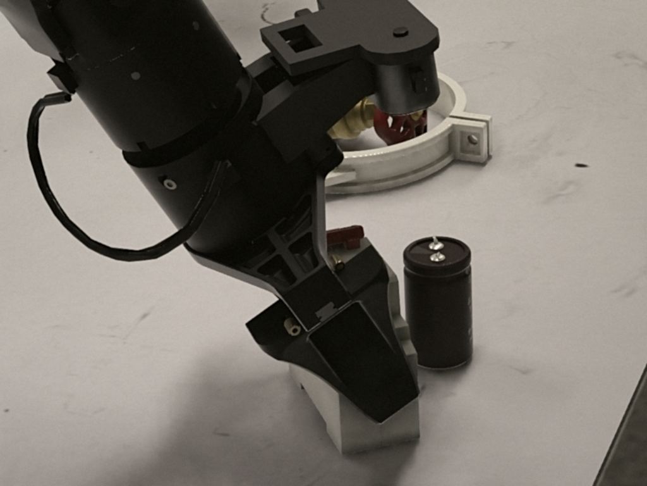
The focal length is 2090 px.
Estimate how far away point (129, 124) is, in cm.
74.8
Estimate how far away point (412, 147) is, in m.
1.026
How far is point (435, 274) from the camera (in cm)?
85.5
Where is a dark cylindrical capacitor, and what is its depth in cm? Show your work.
Position in the image: (433, 305)
Edge pixels: (436, 235), (440, 369)
Apparent size = √((440 − 436)² + (369 − 235)²) = 134 px
Physical size ≈ 5.6 cm
Depth = focal length × physical size / apparent size = 2090 × 5.6 / 134 = 87.3 cm
